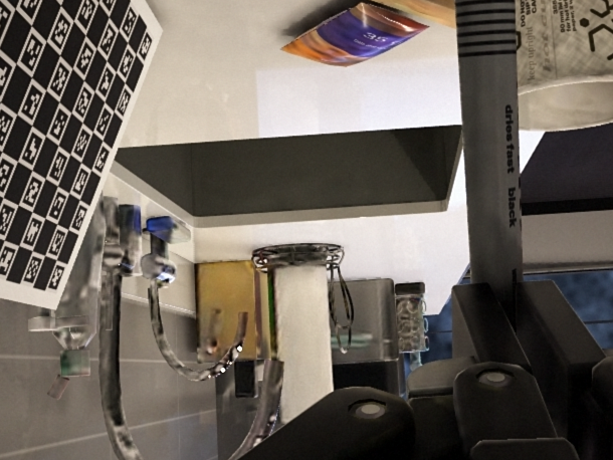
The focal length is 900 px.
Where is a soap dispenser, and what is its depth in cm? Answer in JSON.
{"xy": [43, 324], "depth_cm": 80.2}
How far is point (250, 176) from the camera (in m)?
1.468
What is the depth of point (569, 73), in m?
0.431
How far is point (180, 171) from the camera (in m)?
1.387
